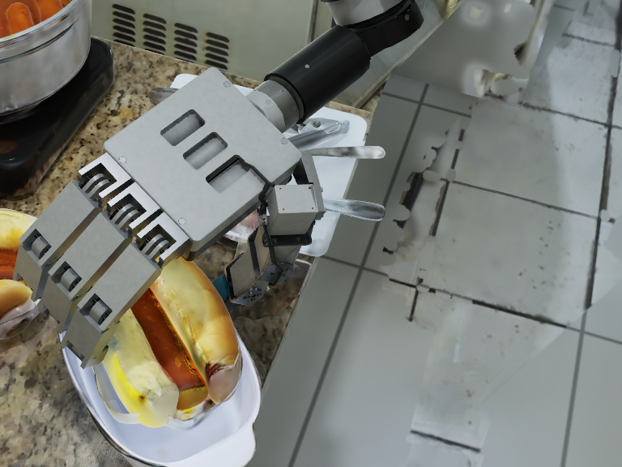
- What's the 3D distance the metal spoon seen at (x=372, y=212) to the silver utensil seen at (x=336, y=152)? Reply in plain English.
- The silver utensil seen at (x=336, y=152) lies at a distance from the metal spoon seen at (x=372, y=212) of about 9.4 cm.
- Say how far pixel (x=56, y=253) is from the hot dog seen at (x=194, y=306). Reply in plain English.
- The distance separating pixel (x=56, y=253) and the hot dog seen at (x=194, y=306) is roughly 12.3 cm.
- What distance separates pixel (x=215, y=327) from pixel (x=249, y=278)? Reply in plain English.
- The direct distance between pixel (x=215, y=327) and pixel (x=249, y=278) works out to 4.8 cm.
- Distance between pixel (x=33, y=269) and pixel (x=23, y=147) please
Reply in plain English.
- As the crow flies, pixel (x=33, y=269) to pixel (x=23, y=147) is 28.3 cm.
